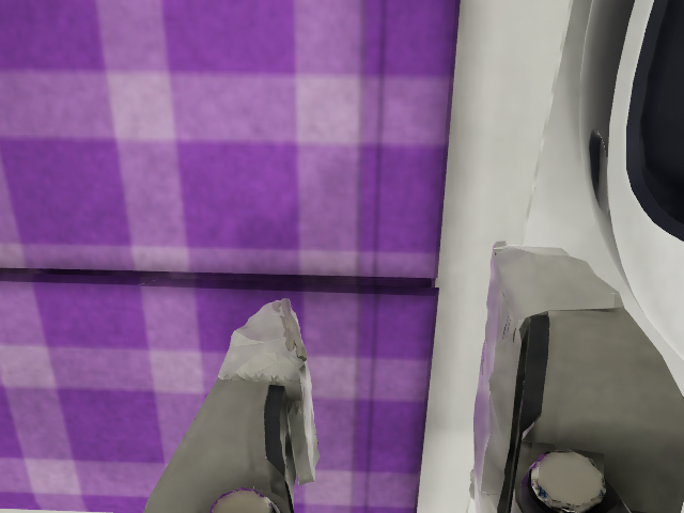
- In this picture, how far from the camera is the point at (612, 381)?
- 84 millimeters
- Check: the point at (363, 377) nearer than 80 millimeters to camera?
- No
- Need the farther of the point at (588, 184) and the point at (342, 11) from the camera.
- The point at (588, 184)
